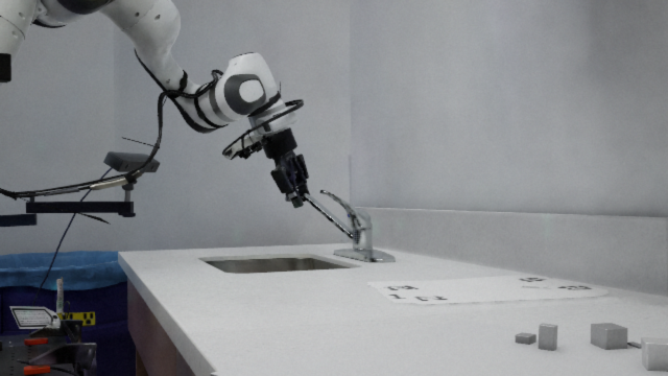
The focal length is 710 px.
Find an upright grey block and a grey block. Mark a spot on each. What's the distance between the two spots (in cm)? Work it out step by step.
Upright grey block: at (547, 337), depth ≈ 58.3 cm
Grey block: at (611, 332), depth ≈ 58.2 cm
Offset across the image ≈ 5.2 cm
Depth offset = 58.3 − 58.2 = 0.1 cm
Distance = √(offset across the image² + depth offset²) = √(5.2² + 0.1²) = 5.2 cm
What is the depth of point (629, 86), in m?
1.004
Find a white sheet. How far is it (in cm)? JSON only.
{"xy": [407, 295], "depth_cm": 95.5}
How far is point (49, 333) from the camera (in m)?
1.279
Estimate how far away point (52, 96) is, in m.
2.309
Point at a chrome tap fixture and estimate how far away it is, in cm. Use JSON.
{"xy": [355, 217], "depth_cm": 151.1}
